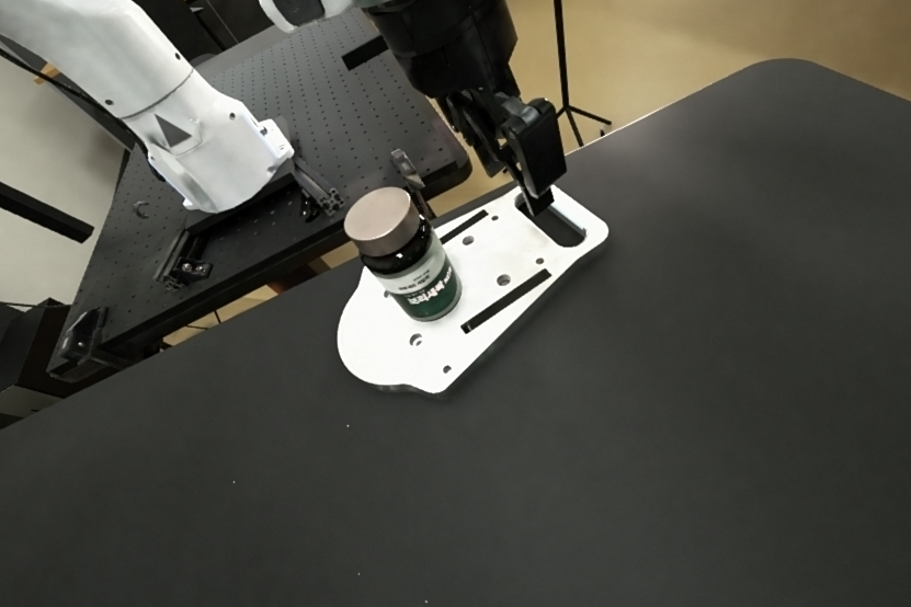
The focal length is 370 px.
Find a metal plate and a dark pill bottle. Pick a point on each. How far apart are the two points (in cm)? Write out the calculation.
Metal plate: at (498, 279), depth ≈ 35.8 cm
Dark pill bottle: at (424, 291), depth ≈ 31.1 cm
Offset in the image plane ≈ 6.7 cm
Depth offset = 35.8 - 31.1 = 4.7 cm
Straight-line distance = √(offset in the image plane² + depth offset²) = √(6.7² + 4.7²) = 8.2 cm
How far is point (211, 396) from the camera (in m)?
0.413
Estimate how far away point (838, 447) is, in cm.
23.2
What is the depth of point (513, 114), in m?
0.218
